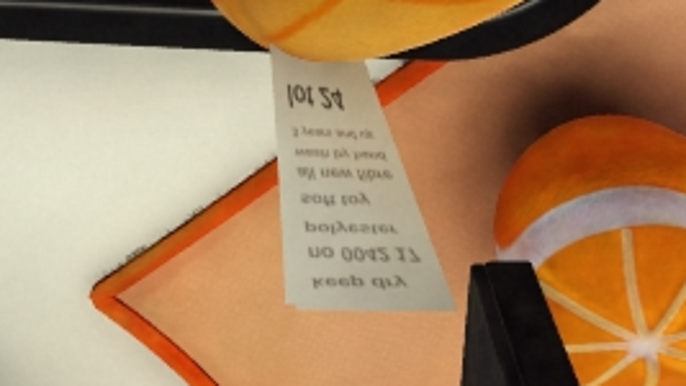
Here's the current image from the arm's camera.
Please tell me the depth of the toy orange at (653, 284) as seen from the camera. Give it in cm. 29.5
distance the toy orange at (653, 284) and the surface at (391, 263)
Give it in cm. 7.2
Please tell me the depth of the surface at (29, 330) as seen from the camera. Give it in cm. 35.1
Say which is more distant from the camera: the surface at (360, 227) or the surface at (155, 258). surface at (155, 258)
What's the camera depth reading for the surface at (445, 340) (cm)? 35.7
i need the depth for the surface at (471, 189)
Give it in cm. 33.9
